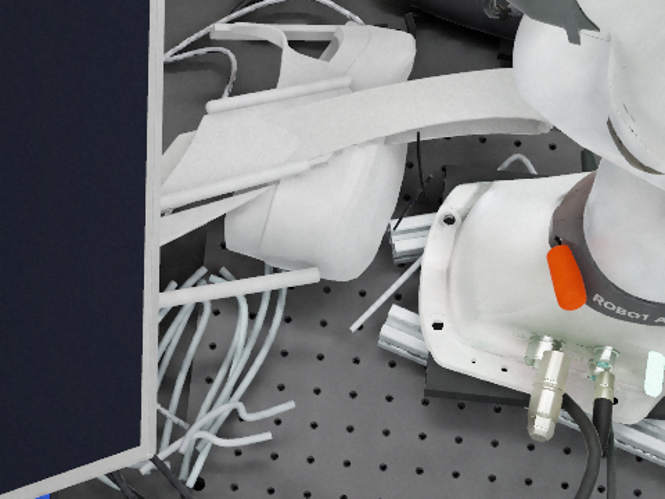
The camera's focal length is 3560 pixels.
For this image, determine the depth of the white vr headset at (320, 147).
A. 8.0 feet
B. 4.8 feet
A
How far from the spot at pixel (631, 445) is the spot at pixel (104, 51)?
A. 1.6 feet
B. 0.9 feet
A
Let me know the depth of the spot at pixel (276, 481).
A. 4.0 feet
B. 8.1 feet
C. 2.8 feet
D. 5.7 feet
B
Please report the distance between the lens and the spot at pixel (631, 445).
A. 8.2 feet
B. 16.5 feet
A
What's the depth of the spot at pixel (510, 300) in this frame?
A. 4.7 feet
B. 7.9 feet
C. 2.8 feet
B
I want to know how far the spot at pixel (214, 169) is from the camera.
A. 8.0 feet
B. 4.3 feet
A
